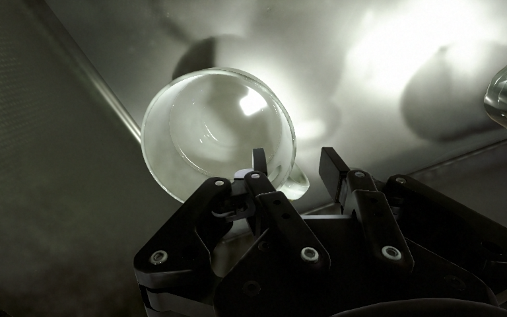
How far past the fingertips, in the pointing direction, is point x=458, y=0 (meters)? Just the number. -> 0.07
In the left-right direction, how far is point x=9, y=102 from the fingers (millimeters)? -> left 189
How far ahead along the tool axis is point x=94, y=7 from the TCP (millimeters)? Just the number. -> 87
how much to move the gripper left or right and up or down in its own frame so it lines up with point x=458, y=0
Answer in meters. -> right 0.14 and up 0.11
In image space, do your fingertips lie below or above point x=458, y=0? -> below
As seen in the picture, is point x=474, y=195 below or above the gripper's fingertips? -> below
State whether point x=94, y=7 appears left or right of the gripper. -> left
